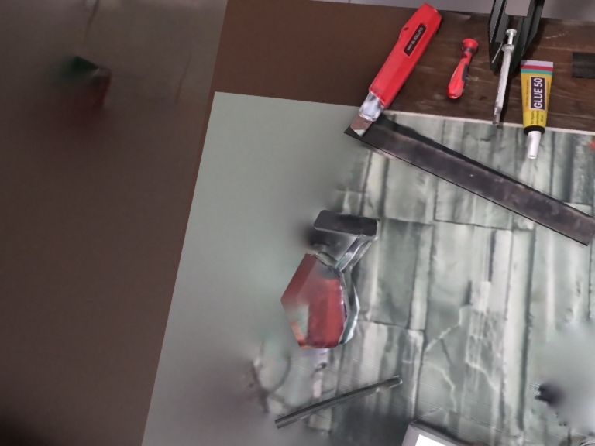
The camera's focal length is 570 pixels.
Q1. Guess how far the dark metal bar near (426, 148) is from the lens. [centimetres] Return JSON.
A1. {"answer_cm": 58.1}

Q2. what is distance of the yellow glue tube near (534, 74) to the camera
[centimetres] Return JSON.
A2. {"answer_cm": 58.2}

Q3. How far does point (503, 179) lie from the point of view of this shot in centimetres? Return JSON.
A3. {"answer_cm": 56.3}

